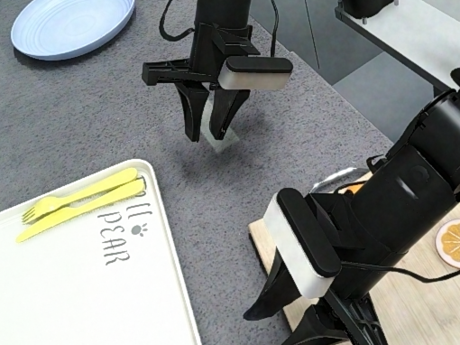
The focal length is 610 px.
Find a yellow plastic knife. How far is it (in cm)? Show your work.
Location: (137, 187)
Edges: (19, 234), (144, 183)
Apparent span = √((144 − 19)² + (234 − 183)²) = 135 px
Real span ≈ 16.5 cm
Distance from the camera = focal length × real span ÷ apparent span = 610 × 16.5 ÷ 135 = 74.6 cm
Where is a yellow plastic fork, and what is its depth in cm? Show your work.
Location: (48, 202)
Edges: (22, 215), (136, 170)
Apparent span = √((136 − 22)² + (215 − 170)²) = 123 px
Real span ≈ 15.3 cm
Distance from the camera = focal length × real span ÷ apparent span = 610 × 15.3 ÷ 123 = 75.9 cm
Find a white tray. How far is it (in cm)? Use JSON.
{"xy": [26, 297], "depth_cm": 69.1}
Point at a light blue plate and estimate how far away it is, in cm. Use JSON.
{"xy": [61, 9], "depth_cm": 109.7}
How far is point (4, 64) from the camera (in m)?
1.025
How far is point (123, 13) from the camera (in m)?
1.046
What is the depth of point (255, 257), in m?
0.670
